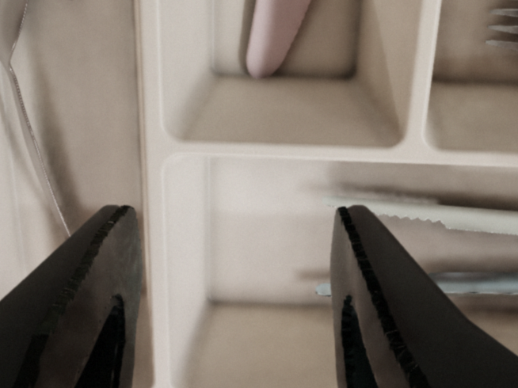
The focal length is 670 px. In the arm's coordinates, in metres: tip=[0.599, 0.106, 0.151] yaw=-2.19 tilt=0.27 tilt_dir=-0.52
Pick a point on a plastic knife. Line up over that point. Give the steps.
Plastic knife: pixel (276, 13)
Spot straight below the gripper: (259, 40)
Offset right in the picture ≈ 0.007 m
Offset up in the picture ≈ 0.010 m
Picture right, in the arm's axes = (cos(yaw), sin(yaw)) = (cos(-2.19), sin(-2.19)) = (-0.580, -0.814)
Picture up, in the arm's axes = (-sin(yaw), cos(yaw)) = (0.814, -0.580)
Move = offset right × picture right + offset up × picture up = 0.007 × (-0.580, -0.814) + 0.010 × (0.814, -0.580) = (0.004, -0.011) m
Goal = tip + move = (0.599, 0.106) + (0.004, -0.011) = (0.603, 0.095) m
Distance to move = √(0.004² + (-0.011)²) = 0.012 m
Already lined up (within 0.02 m)? 0.012 < 0.02, so yes
